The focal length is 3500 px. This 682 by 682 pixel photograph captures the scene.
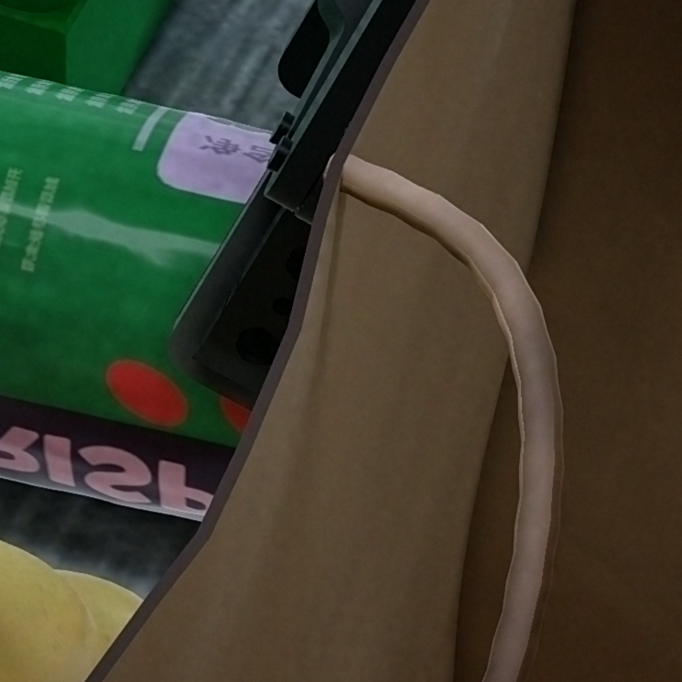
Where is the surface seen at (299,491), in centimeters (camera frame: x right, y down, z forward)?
(-0.3, 1.2, 28.8)

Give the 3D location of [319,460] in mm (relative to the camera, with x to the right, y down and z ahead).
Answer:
(-2, 10, 292)

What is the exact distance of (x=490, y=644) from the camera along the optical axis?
0.46 metres

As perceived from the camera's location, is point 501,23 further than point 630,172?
No

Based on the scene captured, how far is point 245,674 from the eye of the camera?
294mm

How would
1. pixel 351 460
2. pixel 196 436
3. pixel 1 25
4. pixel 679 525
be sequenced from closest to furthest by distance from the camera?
1. pixel 351 460
2. pixel 679 525
3. pixel 196 436
4. pixel 1 25

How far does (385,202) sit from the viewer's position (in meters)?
0.26

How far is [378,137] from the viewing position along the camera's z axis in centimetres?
27.1

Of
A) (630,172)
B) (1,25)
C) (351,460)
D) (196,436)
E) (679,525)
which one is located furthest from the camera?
(1,25)

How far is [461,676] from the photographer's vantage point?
0.47m

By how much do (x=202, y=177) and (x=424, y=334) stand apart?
0.721 ft

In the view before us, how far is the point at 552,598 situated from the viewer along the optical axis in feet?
1.46

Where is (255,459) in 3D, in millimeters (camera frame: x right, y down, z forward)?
(-6, 8, 246)

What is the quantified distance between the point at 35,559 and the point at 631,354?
107 mm

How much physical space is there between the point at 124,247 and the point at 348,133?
0.921 feet

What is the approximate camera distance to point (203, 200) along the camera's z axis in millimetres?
545

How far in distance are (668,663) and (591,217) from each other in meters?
0.07

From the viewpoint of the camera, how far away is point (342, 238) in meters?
0.27

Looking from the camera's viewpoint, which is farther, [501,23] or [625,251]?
[625,251]

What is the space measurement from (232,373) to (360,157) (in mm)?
245

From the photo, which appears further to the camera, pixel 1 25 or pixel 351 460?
pixel 1 25

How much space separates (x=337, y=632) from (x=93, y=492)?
237 mm

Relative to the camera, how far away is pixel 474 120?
0.32 metres
